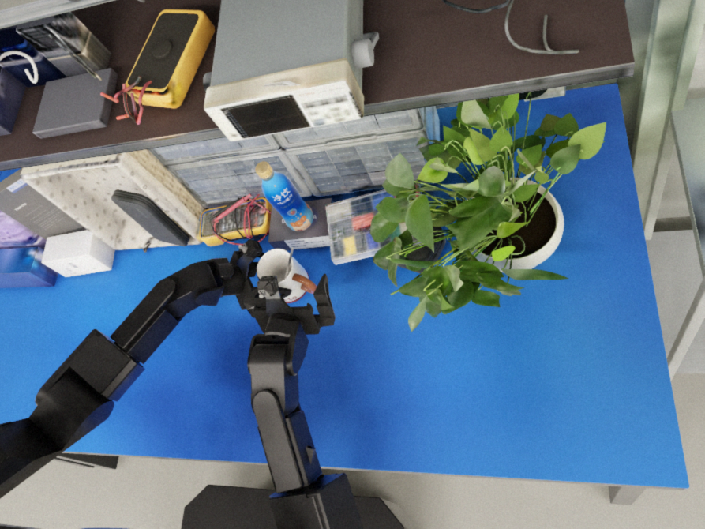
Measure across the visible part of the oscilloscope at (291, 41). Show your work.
Physical size ≈ 22.0 cm
Opposite edges: (213, 55), (363, 29)
Size in pixels = sqrt((363 - 213)^2 + (55 - 29)^2) = 152 px
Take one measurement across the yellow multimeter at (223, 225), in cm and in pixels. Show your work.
Physical size ≈ 16.8 cm
Opposite edges: (199, 235), (265, 210)
Size in pixels = sqrt((265 - 199)^2 + (235 - 210)^2) = 71 px
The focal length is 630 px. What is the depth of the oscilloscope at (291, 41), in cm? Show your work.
Distance from the camera = focal length * physical size / size in pixels = 630 * 22.0 / 152 = 91.2 cm
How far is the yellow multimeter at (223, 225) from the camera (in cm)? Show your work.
Distance from the camera = focal length * physical size / size in pixels = 630 * 16.8 / 71 = 149.1 cm
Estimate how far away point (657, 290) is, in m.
1.676
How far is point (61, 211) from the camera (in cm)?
149.6
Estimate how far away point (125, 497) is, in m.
2.073
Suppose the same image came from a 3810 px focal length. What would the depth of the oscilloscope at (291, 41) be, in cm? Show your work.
Distance from the camera = focal length * physical size / size in pixels = 3810 * 22.0 / 152 = 551.4 cm
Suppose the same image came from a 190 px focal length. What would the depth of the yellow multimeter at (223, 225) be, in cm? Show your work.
Distance from the camera = focal length * physical size / size in pixels = 190 * 16.8 / 71 = 45.0 cm
